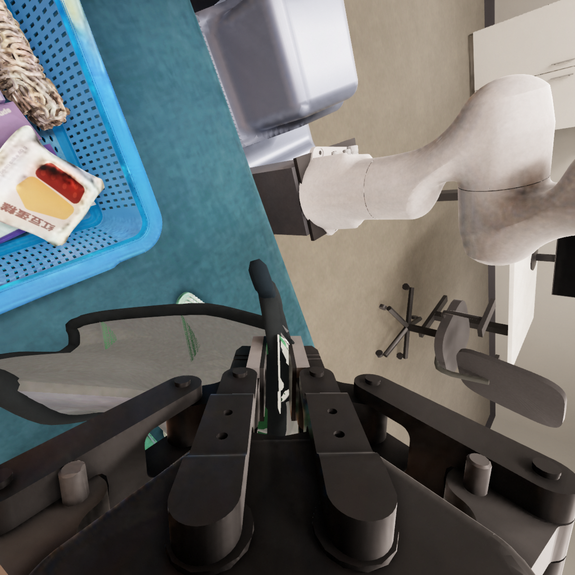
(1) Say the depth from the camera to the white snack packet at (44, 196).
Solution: 331 millimetres
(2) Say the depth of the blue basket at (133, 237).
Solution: 363 millimetres
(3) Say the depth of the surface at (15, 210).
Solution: 318 millimetres
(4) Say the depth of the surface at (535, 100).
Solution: 380 millimetres
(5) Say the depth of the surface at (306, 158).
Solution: 643 millimetres
